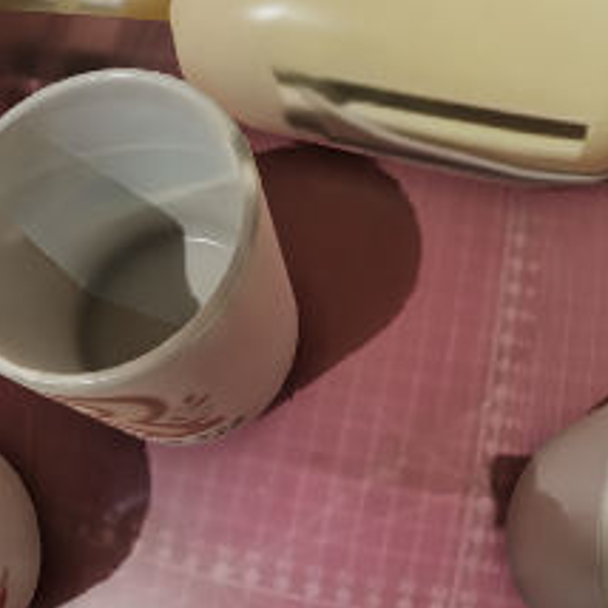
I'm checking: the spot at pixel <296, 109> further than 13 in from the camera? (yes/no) No
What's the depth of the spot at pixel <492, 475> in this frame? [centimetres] 21.8 cm
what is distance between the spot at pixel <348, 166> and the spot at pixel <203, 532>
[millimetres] 146 mm
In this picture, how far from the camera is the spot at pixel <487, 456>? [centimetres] 22.1 cm
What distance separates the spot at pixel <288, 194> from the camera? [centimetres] 25.7 cm
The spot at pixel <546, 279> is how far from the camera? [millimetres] 238 mm
